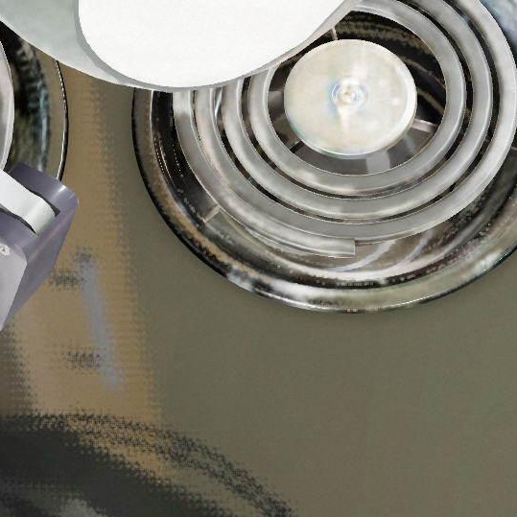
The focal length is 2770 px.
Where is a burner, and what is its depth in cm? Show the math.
Pixel: (351, 114)
Edge pixels: (216, 202), (513, 57)
Size in pixels = √((513 − 216)² + (202 − 57)²) = 331 px
Physical size ≈ 14.2 cm
Distance = focal length × physical size / size in pixels = 2770 × 14.2 / 331 = 118.8 cm
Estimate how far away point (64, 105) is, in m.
1.198
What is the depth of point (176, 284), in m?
1.161
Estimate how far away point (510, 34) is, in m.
1.210
